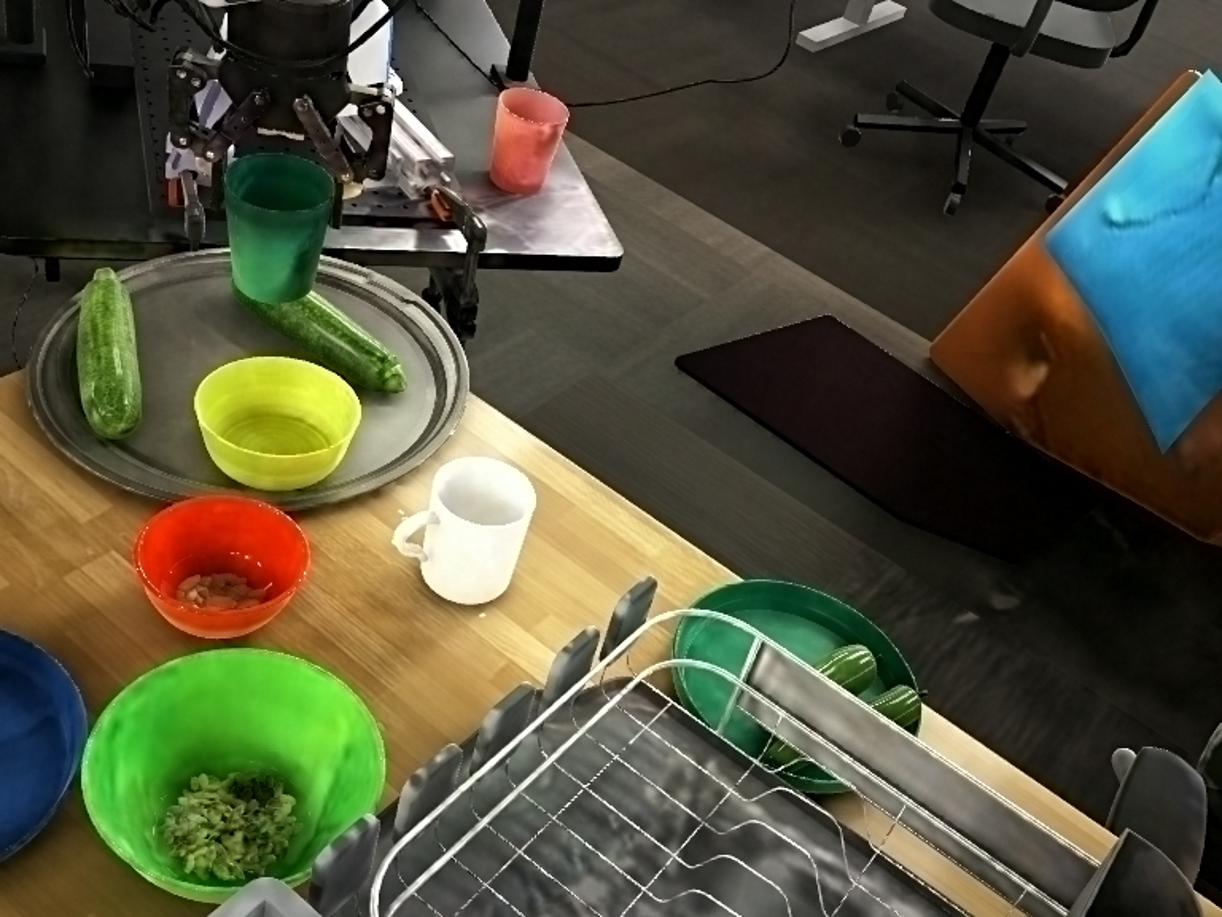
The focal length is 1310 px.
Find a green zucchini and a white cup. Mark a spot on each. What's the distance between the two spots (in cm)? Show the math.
Green zucchini: pixel (107, 347), depth ≈ 98.4 cm
White cup: pixel (470, 489), depth ≈ 94.9 cm
Offset across the image ≈ 29.6 cm
Depth offset = 98.4 − 94.9 = 3.5 cm
Distance = √(offset across the image² + depth offset²) = √(29.6² + 3.5²) = 29.8 cm
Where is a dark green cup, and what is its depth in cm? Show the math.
Location: (288, 187)
Edge pixels: (278, 152), (278, 304)
Apparent size = 304 − 152 = 152 px
Real size ≈ 10.5 cm
Depth = focal length × real size / apparent size = 1310 × 10.5 / 152 = 90.5 cm
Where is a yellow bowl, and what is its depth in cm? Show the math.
Location: (312, 430)
Edge pixels: (199, 423), (358, 423)
Apparent size = 358 − 199 = 159 px
Real size ≈ 11.6 cm
Depth = focal length × real size / apparent size = 1310 × 11.6 / 159 = 95.6 cm
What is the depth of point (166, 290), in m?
1.127
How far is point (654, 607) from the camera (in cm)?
98.1
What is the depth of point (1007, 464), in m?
2.578
